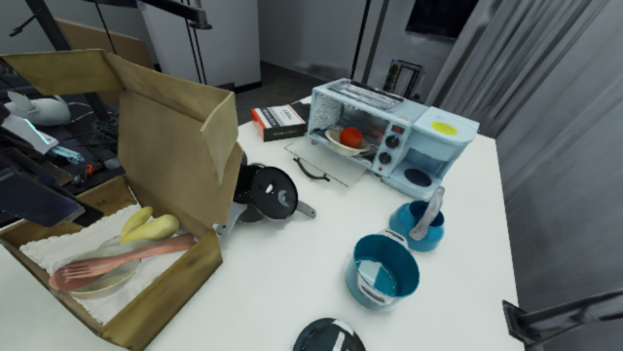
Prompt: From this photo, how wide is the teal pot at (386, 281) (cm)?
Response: 13.4 cm wide.

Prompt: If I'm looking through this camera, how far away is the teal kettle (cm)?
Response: 43.2 cm or so.

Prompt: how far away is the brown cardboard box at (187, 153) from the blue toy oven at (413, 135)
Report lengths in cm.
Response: My estimate is 49.5 cm.

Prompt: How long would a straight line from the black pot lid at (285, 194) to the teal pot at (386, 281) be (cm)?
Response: Best guess: 27.7 cm.

